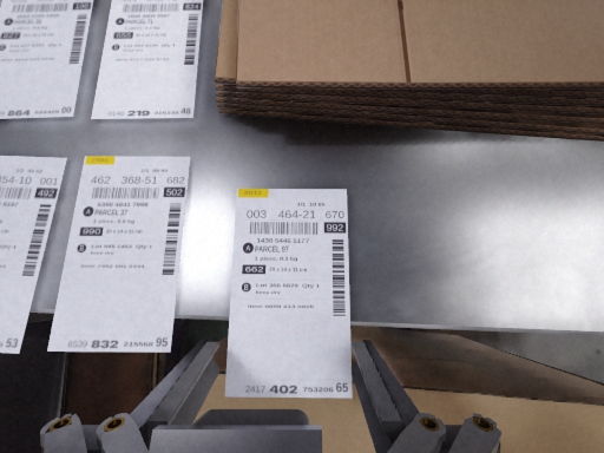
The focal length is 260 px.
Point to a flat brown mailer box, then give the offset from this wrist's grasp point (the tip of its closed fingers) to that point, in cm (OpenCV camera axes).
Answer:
(465,104), offset (11.6, -15.8, -0.7)

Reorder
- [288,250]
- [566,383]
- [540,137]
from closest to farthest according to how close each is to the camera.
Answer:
[288,250], [540,137], [566,383]

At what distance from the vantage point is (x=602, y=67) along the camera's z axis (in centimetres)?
14.8

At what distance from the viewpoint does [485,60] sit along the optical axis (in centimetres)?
14.8

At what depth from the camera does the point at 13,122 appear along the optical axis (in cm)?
19.8

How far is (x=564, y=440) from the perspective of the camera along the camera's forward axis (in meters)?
0.317

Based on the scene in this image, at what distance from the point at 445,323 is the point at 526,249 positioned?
78mm

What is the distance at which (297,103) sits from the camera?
6.95 inches

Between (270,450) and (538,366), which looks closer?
(270,450)

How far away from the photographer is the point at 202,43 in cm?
21.3

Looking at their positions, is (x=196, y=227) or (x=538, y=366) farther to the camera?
(x=538, y=366)

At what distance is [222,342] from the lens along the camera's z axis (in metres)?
0.482

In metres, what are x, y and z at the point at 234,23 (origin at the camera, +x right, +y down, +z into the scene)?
(-0.042, -0.125, 0.159)

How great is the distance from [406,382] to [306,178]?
32.3cm

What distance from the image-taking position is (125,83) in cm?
20.1

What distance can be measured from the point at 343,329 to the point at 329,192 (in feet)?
0.297

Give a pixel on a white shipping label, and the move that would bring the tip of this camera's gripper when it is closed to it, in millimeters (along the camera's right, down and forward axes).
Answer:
[143,48], offset (-117, -222, 33)

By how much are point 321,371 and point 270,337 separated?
0.037 meters

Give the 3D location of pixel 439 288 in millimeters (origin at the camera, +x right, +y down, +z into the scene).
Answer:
(91, 41, 171)
